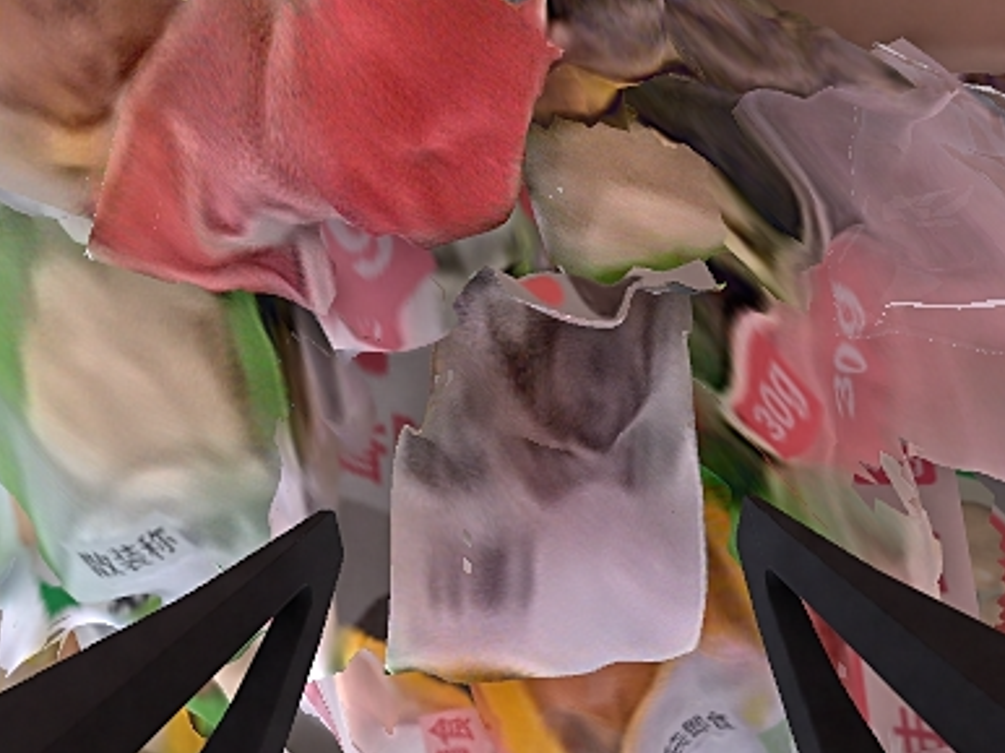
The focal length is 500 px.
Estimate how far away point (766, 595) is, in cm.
9.8
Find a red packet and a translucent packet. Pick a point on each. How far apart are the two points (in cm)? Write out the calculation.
Red packet: pixel (363, 89), depth ≈ 12.4 cm
Translucent packet: pixel (485, 553), depth ≈ 11.6 cm
Difference across the image ≈ 11.6 cm
Depth difference = 12.4 - 11.6 = 0.8 cm
Straight-line distance = √(difference across the image² + depth difference²) = √(11.6² + 0.8²) = 11.6 cm
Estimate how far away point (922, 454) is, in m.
0.132
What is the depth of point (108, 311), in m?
0.137
